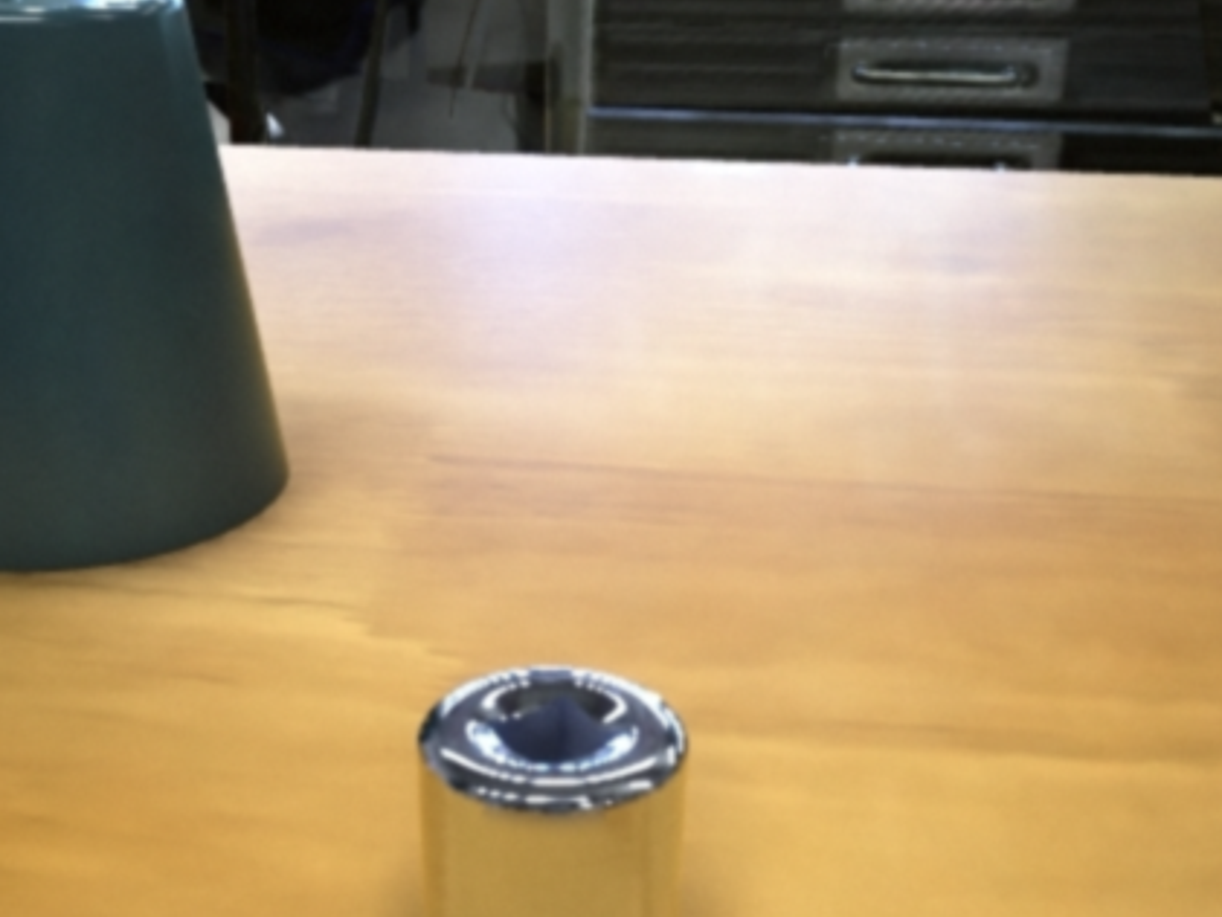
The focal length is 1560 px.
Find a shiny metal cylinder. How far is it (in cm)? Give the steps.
Pixel: (532, 903)
Edge pixels: (420, 850), (681, 850)
Size in pixels = 681 - 420 = 261 px
True size ~ 2.6 cm
Distance = focal length * true size / size in pixels = 1560 * 2.6 / 261 = 15.5 cm
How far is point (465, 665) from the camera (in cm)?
22.7
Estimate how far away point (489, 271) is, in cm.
42.4
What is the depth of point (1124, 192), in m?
0.511
